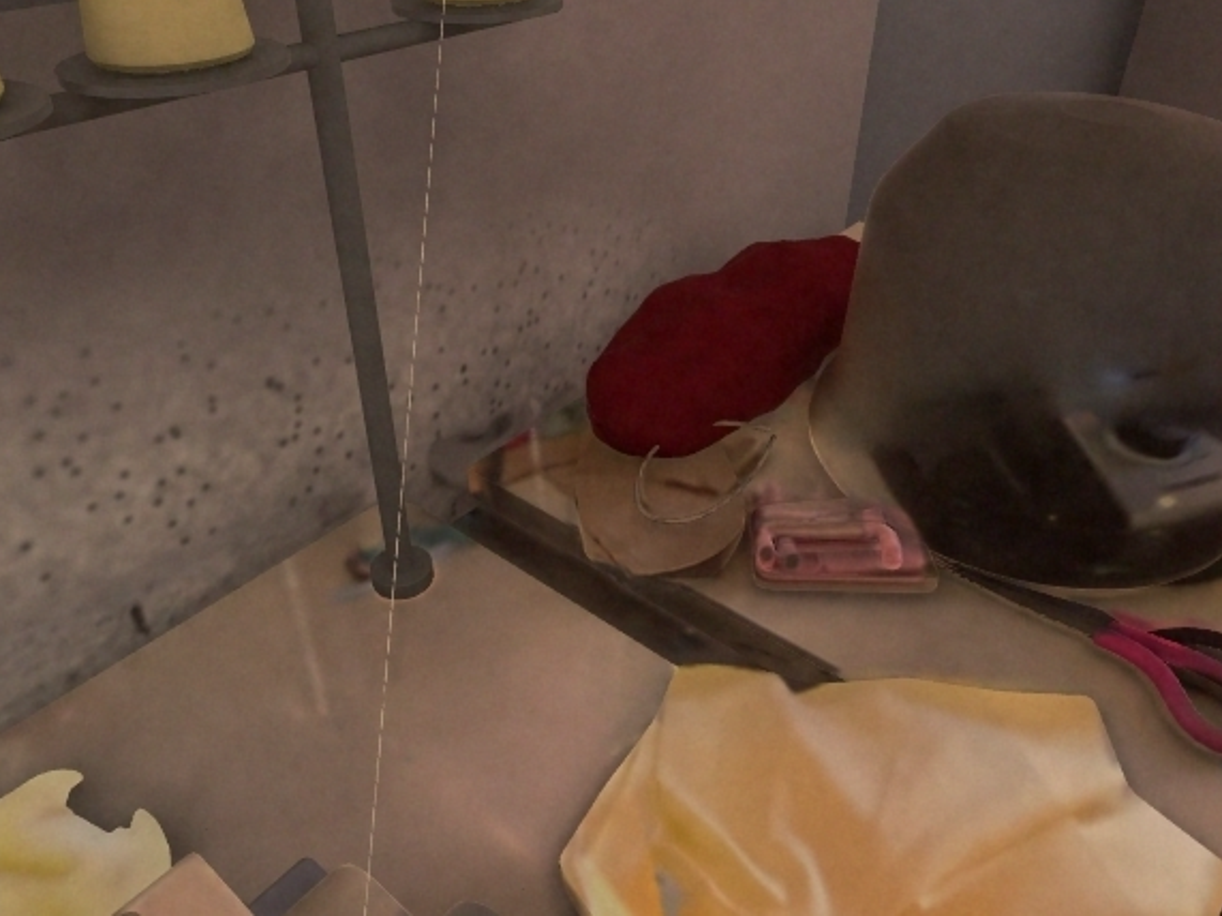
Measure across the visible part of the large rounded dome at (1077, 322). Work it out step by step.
True size ≈ 30.5 cm
Endpoints: (1002, 577), (1144, 100)
Apparent size = √((1144 - 1002)² + (577 - 100)²) = 498 px
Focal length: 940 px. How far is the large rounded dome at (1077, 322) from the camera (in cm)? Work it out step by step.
Distance = focal length · true size / apparent size = 940 · 30.5 / 498 = 57.6 cm
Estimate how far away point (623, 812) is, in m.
0.453
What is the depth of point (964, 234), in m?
0.549
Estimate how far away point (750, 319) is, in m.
0.719
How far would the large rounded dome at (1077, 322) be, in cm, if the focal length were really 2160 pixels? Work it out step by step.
Distance = focal length · true size / apparent size = 2160 · 30.5 / 498 = 132.3 cm
